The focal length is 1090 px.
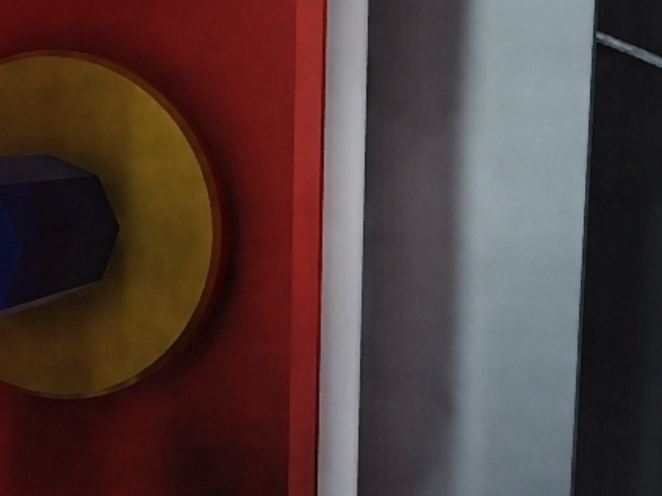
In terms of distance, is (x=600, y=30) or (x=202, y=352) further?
(x=600, y=30)

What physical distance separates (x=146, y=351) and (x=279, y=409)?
0.02m

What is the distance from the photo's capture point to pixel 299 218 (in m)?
0.09

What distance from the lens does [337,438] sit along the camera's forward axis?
0.388 feet

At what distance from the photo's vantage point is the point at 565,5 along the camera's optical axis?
0.15 m

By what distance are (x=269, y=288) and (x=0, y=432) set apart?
0.168 ft

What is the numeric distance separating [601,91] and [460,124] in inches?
26.10

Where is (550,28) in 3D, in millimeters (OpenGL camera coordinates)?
(31, 31, -152)

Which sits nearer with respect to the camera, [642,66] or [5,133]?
[5,133]

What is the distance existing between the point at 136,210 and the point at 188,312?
0.02 m

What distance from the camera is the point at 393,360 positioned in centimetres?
16.3

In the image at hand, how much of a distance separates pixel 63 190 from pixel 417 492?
68mm

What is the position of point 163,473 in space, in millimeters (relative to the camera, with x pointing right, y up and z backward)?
(-26, -35, -171)

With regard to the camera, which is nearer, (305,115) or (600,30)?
(305,115)

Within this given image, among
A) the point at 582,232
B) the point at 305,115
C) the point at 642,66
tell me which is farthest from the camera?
the point at 642,66

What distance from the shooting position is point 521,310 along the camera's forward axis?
15.7cm

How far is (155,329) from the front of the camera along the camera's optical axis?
0.16 metres

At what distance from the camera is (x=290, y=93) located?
159mm

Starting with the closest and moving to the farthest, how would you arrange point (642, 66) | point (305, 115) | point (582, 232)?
1. point (305, 115)
2. point (582, 232)
3. point (642, 66)

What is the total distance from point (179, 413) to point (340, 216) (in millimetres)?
67

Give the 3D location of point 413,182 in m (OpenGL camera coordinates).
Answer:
(0.012, 0.010, -0.159)

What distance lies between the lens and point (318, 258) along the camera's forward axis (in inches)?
3.64

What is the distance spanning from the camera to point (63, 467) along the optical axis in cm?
17.5
